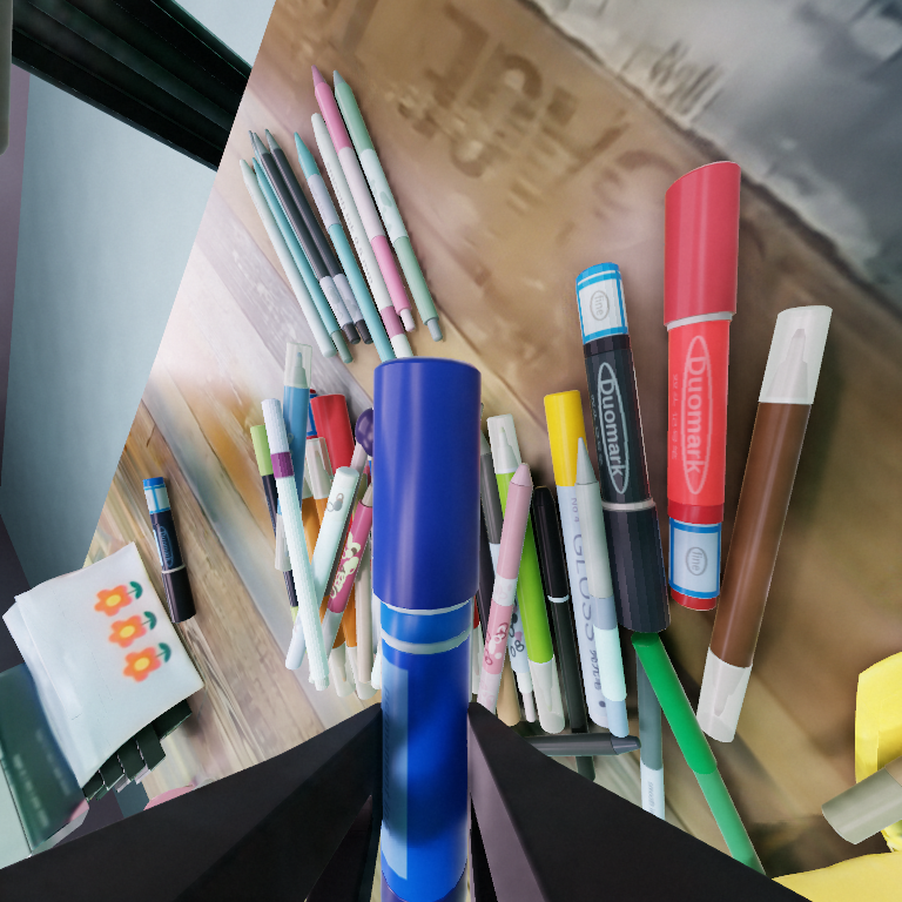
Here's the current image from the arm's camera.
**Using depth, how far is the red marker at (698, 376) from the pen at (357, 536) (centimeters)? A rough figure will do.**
16 centimeters

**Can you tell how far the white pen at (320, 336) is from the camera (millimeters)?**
201 millimeters

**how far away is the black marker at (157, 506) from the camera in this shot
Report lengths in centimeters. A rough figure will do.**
33 centimeters

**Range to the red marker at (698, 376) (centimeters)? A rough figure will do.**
11 centimeters

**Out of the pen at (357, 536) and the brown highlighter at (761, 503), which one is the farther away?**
the pen

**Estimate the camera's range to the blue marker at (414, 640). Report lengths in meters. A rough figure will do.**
0.06 meters

